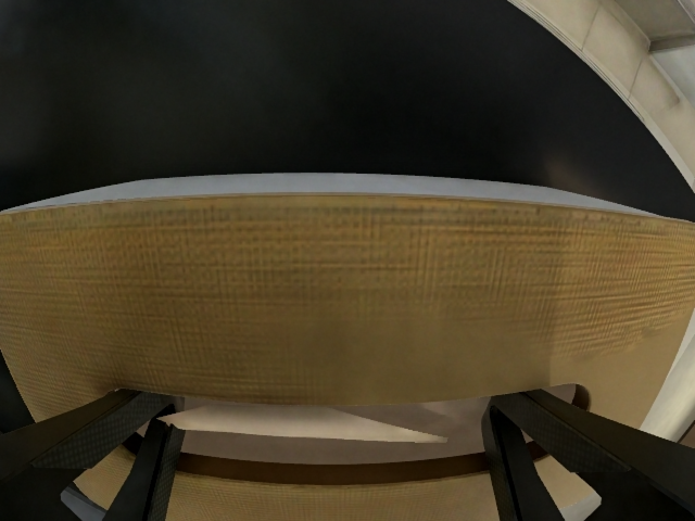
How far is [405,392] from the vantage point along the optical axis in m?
0.070

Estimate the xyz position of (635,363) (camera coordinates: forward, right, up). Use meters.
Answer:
(0.073, 0.086, -0.031)

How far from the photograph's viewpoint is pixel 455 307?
0.064 metres

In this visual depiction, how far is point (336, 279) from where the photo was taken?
6.1cm

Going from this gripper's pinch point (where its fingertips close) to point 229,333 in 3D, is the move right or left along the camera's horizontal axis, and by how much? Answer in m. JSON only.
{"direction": "left", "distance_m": 0.018}

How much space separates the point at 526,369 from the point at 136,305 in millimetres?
87

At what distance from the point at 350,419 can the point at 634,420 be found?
104 mm

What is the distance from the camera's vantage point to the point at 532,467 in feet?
0.245

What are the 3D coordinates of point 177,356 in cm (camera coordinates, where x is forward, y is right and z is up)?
(6.5, -3.6, -2.1)

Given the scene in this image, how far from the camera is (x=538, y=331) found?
0.219ft

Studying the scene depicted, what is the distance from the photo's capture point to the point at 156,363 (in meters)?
0.066

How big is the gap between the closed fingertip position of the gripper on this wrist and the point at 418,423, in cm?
3.1

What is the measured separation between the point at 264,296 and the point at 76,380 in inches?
2.49

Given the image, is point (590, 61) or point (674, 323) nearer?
point (674, 323)

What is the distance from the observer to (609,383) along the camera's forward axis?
7.5cm

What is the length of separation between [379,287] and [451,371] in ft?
0.086

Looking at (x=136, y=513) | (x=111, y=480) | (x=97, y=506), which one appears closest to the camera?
(x=136, y=513)

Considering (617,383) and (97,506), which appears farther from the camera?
(97,506)

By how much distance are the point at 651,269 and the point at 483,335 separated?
2.02 inches

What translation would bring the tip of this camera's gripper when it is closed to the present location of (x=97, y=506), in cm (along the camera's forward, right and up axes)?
(11.3, -23.9, -20.1)

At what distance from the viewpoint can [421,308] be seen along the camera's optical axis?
0.208 ft

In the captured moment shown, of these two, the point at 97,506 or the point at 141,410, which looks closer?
the point at 141,410

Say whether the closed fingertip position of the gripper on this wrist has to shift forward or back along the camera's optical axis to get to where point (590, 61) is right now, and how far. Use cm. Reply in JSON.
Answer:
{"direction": "forward", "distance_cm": 49.7}

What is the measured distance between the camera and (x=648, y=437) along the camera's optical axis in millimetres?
42

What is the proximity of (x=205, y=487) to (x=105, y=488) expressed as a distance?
0.051 metres

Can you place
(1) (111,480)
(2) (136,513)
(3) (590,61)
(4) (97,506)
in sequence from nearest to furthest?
1. (2) (136,513)
2. (1) (111,480)
3. (4) (97,506)
4. (3) (590,61)

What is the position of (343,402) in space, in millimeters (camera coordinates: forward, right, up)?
(70, -1, -31)
